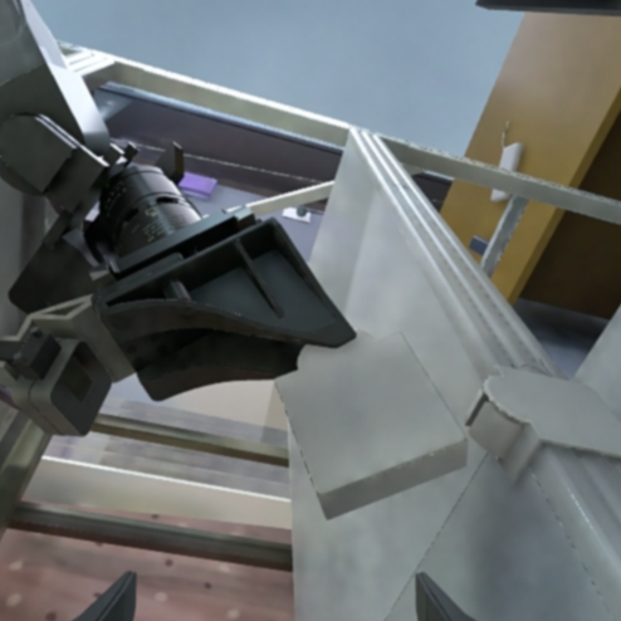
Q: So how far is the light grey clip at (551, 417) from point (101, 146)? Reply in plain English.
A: The light grey clip at (551, 417) and point (101, 146) are 12.1 inches apart.
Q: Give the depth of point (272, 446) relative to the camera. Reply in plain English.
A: Point (272, 446) lies at roughly 40.9 inches from the camera.
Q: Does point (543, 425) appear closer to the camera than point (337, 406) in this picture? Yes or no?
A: No.
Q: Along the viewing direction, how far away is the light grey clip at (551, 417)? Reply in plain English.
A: Looking through the camera, the light grey clip at (551, 417) is about 10.9 inches away.
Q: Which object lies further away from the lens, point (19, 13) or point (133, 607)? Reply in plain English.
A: Seen from the camera, of point (19, 13) and point (133, 607) the further one is point (19, 13).
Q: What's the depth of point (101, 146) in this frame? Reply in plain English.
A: Point (101, 146) lies at roughly 14.1 inches from the camera.
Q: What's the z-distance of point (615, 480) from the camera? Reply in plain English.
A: In this image, the depth of point (615, 480) is roughly 9.9 inches.
